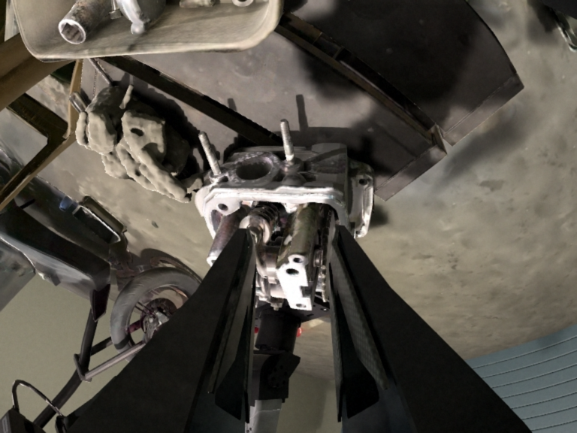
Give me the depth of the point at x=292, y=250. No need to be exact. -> ~17 cm
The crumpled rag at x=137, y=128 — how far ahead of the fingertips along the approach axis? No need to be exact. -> ~12 cm
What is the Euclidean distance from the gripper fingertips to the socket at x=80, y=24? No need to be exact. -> ~17 cm
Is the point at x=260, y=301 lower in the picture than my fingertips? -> Yes
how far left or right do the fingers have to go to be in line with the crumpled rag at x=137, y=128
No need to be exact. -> Left 12 cm
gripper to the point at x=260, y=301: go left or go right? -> Left
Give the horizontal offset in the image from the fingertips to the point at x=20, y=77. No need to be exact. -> Left 35 cm
